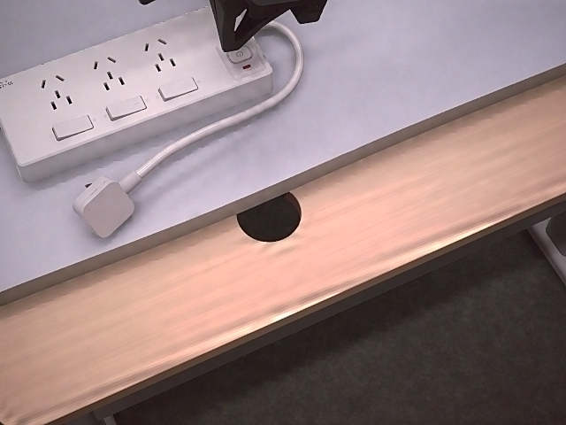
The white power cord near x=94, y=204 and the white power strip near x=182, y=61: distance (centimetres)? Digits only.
15.0

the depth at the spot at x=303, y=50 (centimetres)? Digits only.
82.6

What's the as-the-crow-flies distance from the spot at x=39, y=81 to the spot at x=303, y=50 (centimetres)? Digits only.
22.2

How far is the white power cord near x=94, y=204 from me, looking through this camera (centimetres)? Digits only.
71.1

